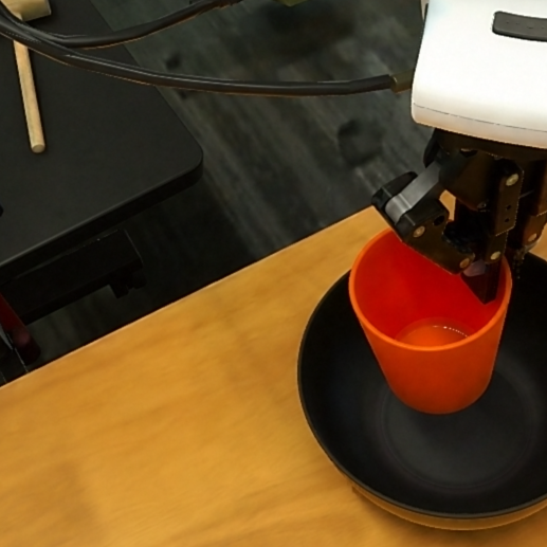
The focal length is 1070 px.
The surface at <436, 301> appears at a camera distance of 0.578 m.
The real-world distance between the surface at <221, 289> and the surface at <275, 500> is approximately 0.152 m.
The distance between the lens and the surface at <452, 473> is 0.609 m.
The photo places the surface at <459, 532> at a depth of 0.594 m.
